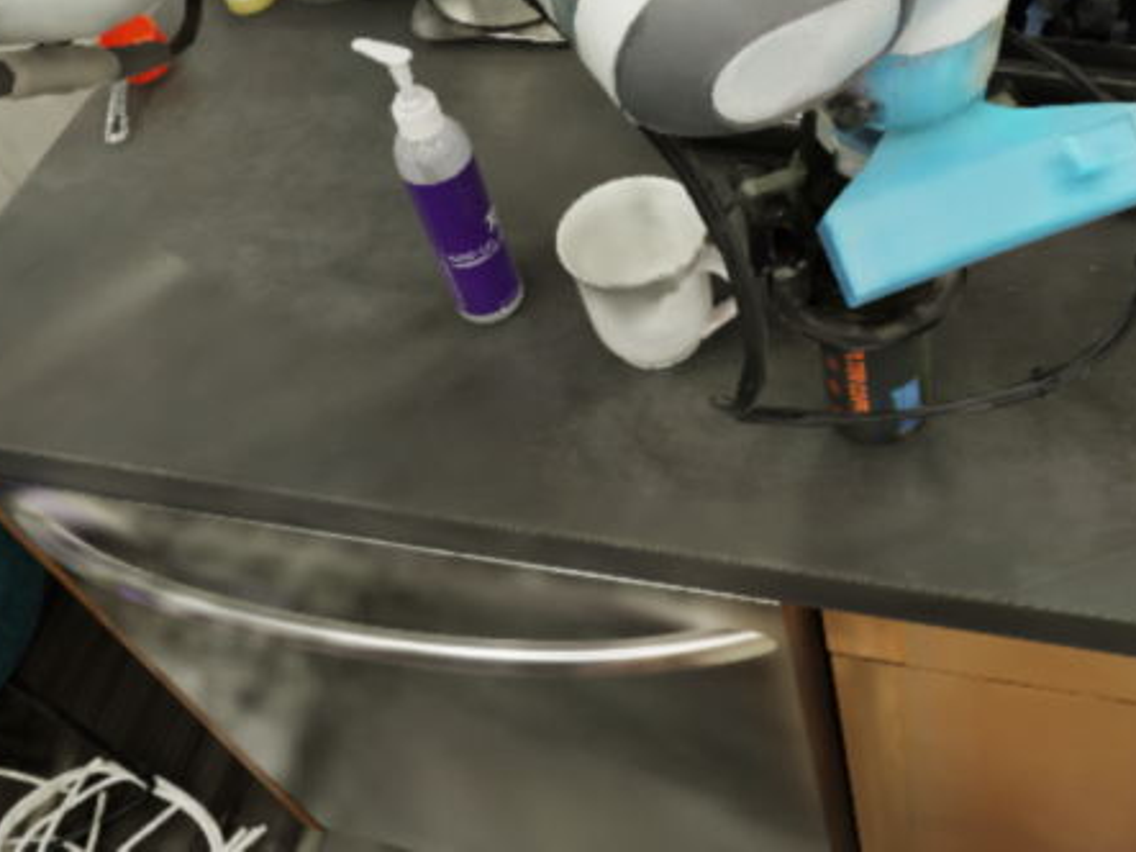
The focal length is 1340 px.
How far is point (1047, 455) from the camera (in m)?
0.757
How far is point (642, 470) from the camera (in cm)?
80.4
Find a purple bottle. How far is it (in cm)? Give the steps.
Pixel: (455, 191)
Edges: (405, 188), (476, 161)
Apparent size = √((476 - 405)² + (188 - 161)²) = 76 px
Actual size ≈ 4.6 cm
Distance = focal length · actual size / apparent size = 1340 · 4.6 / 76 = 81.1 cm
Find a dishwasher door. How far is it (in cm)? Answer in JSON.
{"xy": [570, 707], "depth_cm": 98.1}
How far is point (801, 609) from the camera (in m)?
0.839
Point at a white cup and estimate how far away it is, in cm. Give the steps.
Pixel: (614, 265)
Edges: (604, 185), (689, 354)
Apparent size = √((689 - 604)² + (354 - 185)²) = 189 px
Actual size ≈ 11.7 cm
Distance = focal length · actual size / apparent size = 1340 · 11.7 / 189 = 83.0 cm
